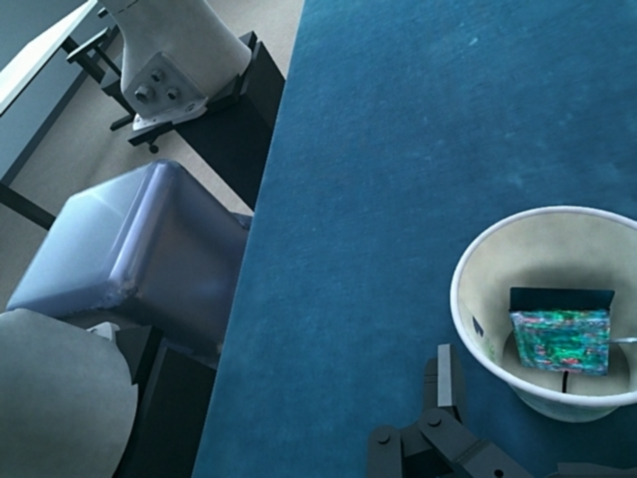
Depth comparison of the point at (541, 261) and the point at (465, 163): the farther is the point at (465, 163).
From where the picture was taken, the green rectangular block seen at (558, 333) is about 162 millimetres away.
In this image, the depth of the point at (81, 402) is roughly 266 millimetres.
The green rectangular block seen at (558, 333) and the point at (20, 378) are 302 millimetres apart.
